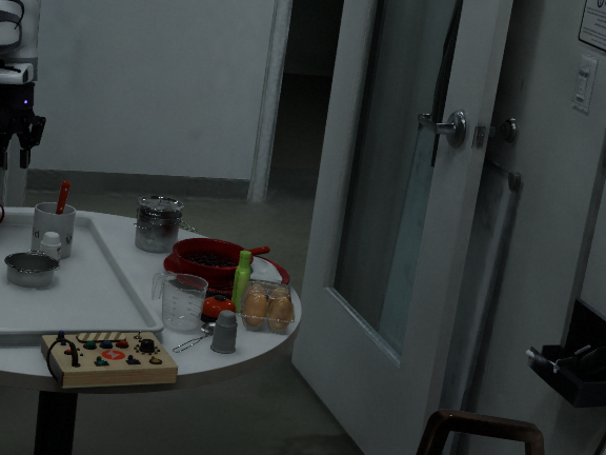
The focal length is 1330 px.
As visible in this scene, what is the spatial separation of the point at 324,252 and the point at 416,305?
2.115ft

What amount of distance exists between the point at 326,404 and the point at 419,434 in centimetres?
62.4

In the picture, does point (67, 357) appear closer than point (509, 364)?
Yes

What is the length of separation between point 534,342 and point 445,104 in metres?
0.623

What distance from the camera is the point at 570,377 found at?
9.425 feet

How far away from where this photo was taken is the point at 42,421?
2.637m

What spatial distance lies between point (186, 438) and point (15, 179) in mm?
869

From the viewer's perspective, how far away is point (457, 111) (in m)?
3.179

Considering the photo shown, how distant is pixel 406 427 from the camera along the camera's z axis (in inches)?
134.69

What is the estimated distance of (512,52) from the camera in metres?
3.255

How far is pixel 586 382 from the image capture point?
2715 millimetres

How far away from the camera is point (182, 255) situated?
269.1 centimetres

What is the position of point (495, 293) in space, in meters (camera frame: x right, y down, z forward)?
(0.478, 0.164, 3.297)

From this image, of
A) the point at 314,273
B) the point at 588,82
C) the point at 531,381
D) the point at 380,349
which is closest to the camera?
the point at 588,82

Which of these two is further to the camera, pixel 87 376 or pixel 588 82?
pixel 588 82

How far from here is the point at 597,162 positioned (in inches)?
113.43

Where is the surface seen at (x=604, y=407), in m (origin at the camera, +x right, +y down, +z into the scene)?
(0.642, 0.382, 2.820)
